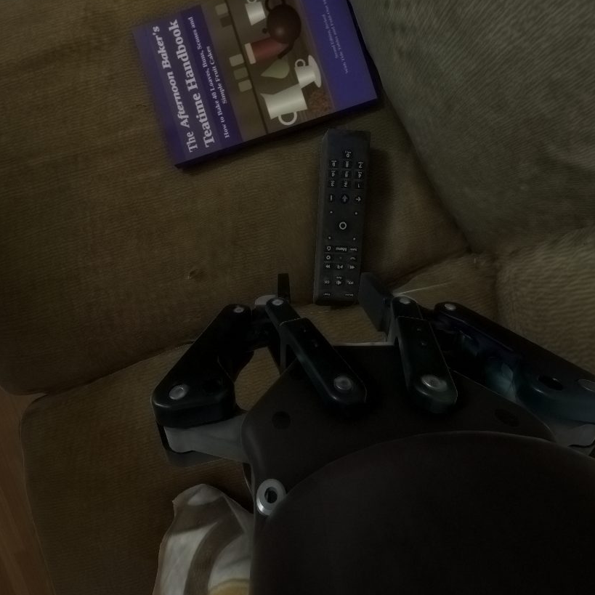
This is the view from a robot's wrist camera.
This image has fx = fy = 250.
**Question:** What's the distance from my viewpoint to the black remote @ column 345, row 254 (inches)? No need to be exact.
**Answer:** 10 in.

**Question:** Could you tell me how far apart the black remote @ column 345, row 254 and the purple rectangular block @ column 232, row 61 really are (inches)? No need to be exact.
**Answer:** 9 in.

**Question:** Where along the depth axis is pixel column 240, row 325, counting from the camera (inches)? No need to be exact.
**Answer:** 4 in.

